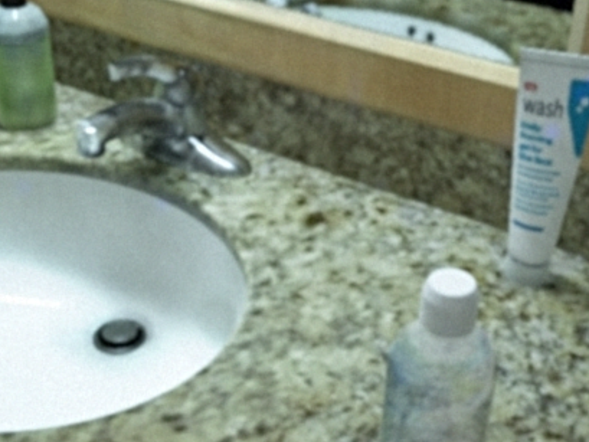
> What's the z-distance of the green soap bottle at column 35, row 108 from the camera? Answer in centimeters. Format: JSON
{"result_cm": 97.3}
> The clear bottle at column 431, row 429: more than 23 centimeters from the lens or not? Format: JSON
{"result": true}
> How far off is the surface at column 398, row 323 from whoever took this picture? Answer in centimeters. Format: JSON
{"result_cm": 73.1}
